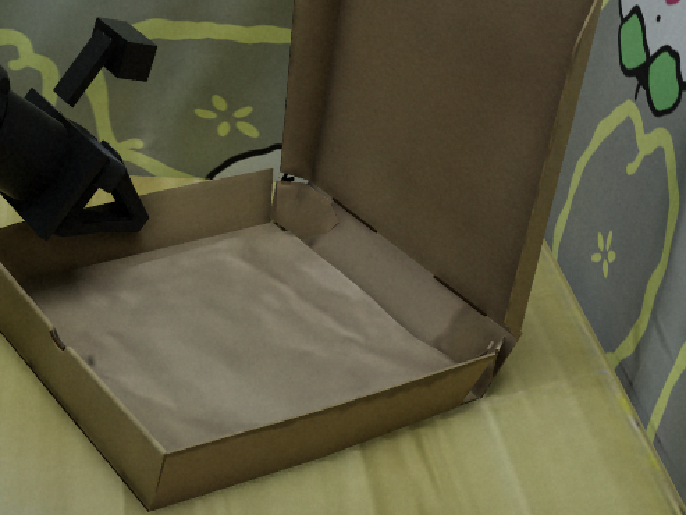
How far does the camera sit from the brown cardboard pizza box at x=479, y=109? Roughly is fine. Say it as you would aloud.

Eighty-five centimetres.

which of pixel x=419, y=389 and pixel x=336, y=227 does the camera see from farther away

Pixel x=336, y=227.

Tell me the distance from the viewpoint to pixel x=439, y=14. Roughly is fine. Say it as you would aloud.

Eighty-six centimetres.

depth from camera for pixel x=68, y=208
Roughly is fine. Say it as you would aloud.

Eighty-three centimetres.

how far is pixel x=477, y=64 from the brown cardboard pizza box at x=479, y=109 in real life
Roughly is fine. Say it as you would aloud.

Three centimetres.

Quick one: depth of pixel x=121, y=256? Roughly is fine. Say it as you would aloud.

Ninety-four centimetres.

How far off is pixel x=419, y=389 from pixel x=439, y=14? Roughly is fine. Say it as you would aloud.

Twenty-four centimetres.

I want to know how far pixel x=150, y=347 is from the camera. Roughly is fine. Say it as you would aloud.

Eighty-five centimetres.

